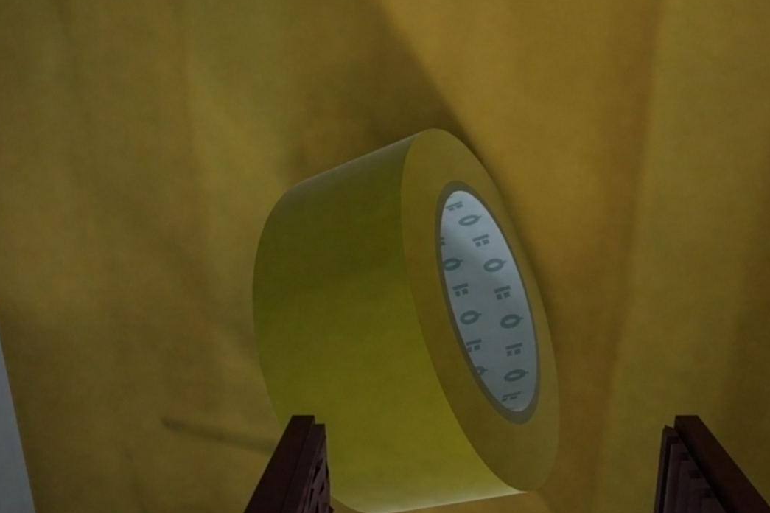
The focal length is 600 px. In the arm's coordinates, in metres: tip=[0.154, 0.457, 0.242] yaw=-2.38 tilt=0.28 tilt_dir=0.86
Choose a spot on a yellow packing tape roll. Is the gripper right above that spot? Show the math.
Yellow packing tape roll: at (405, 404)
Spot straight below the gripper: (568, 212)
Gap right in the image ≈ -0.030 m
Gap up in the image ≈ -0.018 m
Image right, in the arm's axes = (cos(yaw), sin(yaw)) = (cos(-2.38), sin(-2.38)) = (-0.724, -0.690)
Image up, in the arm's axes = (-sin(yaw), cos(yaw)) = (0.690, -0.724)
Move = gap right × image right + gap up × image up = -0.030 × (-0.724, -0.690) + (-0.018) × (0.690, -0.724) = (0.009, 0.034) m
Target = tip + move = (0.154, 0.457) + (0.009, 0.034) = (0.163, 0.491) m
Distance to move = √(0.009² + 0.034²) = 0.035 m
Lined up (within 0.02 m)? 0.035 ≥ 0.02, so no
